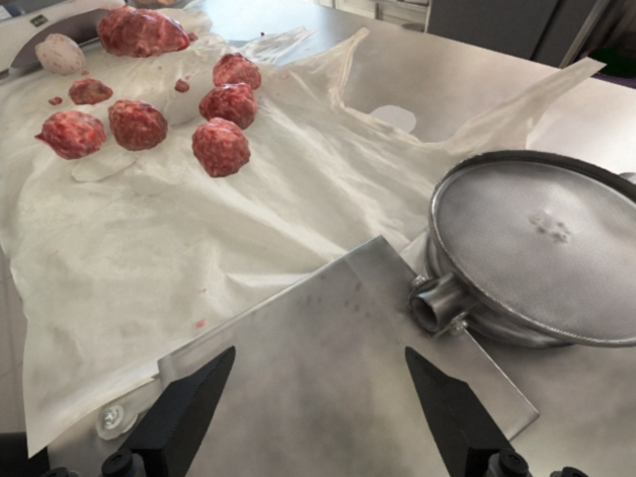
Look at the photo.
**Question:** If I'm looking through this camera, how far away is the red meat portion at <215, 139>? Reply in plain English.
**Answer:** The distance between the lens and the red meat portion at <215, 139> is 314 mm.

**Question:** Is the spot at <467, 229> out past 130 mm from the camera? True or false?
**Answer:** True

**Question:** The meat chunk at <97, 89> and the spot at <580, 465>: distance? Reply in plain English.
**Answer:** The straight-line distance between the meat chunk at <97, 89> and the spot at <580, 465> is 766 mm.

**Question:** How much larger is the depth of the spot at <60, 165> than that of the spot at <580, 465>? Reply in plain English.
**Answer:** In this image, the spot at <60, 165> is behind the spot at <580, 465> by roughly 252 mm.

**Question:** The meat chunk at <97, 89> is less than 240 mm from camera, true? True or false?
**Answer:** False

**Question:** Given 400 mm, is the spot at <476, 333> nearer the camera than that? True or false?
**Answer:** True

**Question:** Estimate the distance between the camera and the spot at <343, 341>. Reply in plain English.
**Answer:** From where the picture was taken, the spot at <343, 341> is about 187 mm away.

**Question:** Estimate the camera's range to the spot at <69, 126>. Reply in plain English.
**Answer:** The distance between the lens and the spot at <69, 126> is 391 mm.

